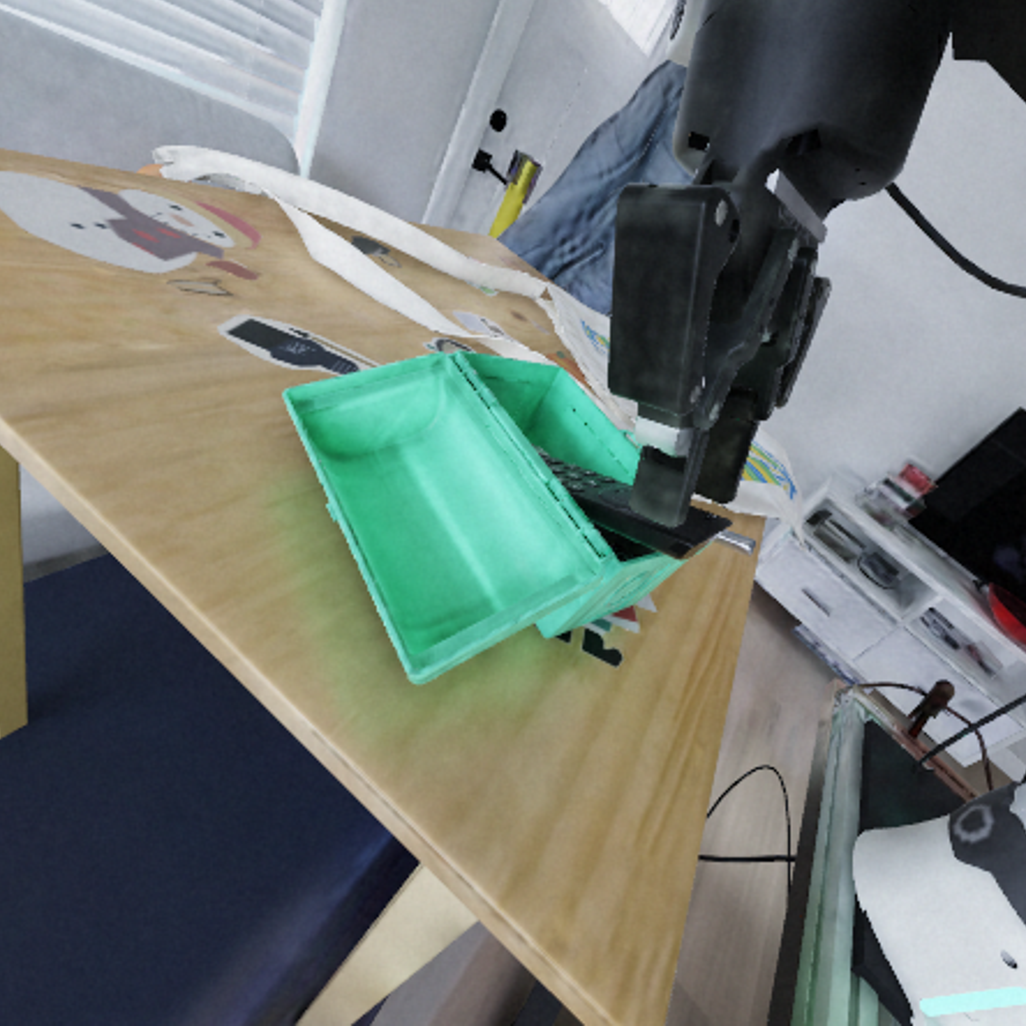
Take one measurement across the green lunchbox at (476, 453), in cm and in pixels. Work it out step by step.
True size ≈ 14.5 cm
Edges: (436, 354), (551, 637)
Apparent size = √((551 - 436)² + (637 - 354)²) = 305 px
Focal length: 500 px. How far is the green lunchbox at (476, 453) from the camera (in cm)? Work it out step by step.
Depth = focal length × true size / apparent size = 500 × 14.5 / 305 = 23.8 cm
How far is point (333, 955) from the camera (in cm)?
48.3
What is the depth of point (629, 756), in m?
0.196
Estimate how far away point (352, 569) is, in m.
0.196
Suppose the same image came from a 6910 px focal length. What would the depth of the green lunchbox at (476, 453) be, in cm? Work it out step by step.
Depth = focal length × true size / apparent size = 6910 × 14.5 / 305 = 328.5 cm
